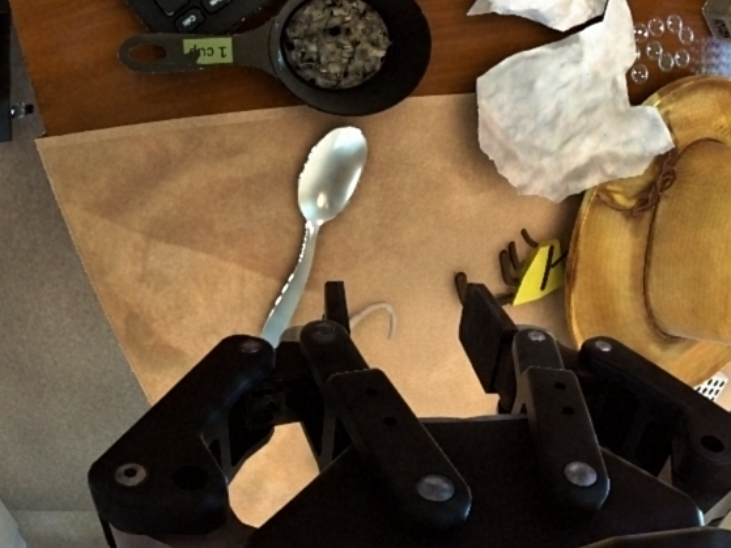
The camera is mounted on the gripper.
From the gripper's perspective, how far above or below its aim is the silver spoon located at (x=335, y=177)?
0.011 meters up

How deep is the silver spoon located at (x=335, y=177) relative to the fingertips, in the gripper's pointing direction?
about 0.169 meters

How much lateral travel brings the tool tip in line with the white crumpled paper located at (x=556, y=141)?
0.133 meters right

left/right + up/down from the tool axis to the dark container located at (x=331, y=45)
0.021 meters left, 0.096 meters up

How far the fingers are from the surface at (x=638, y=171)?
about 0.259 meters

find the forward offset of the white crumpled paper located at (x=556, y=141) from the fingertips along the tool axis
about 0.158 meters

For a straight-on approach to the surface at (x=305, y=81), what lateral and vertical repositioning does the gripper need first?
0.037 meters left, 0.074 meters up

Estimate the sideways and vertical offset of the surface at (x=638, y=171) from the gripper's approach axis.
0.205 meters right, 0.026 meters up

